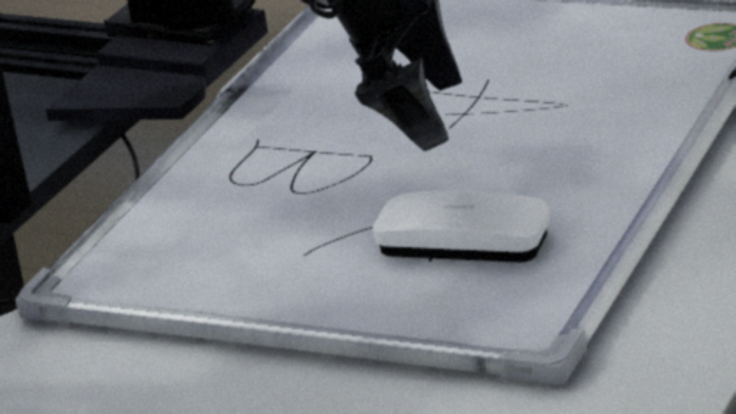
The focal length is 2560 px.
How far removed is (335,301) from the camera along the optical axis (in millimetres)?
1899

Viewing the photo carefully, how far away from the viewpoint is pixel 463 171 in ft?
6.723

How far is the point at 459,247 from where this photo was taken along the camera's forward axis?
6.293 feet

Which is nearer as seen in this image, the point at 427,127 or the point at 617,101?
the point at 427,127

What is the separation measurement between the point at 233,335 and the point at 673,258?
13.14 inches

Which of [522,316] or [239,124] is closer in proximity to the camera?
[522,316]

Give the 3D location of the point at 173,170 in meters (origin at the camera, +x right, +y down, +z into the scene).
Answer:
(-0.161, -0.030, 2.118)

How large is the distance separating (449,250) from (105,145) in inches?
19.51

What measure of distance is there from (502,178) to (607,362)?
0.269 metres

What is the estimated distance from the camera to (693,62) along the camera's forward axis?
7.105 feet

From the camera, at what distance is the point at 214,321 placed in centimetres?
188.8

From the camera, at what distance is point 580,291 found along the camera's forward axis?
186.5 centimetres

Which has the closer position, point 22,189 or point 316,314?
point 316,314

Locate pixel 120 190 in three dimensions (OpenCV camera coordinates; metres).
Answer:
(-0.368, -0.025, 3.807)

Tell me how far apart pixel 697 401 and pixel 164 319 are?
41.0cm

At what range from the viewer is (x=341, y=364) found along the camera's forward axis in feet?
6.063

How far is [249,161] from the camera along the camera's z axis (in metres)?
2.114
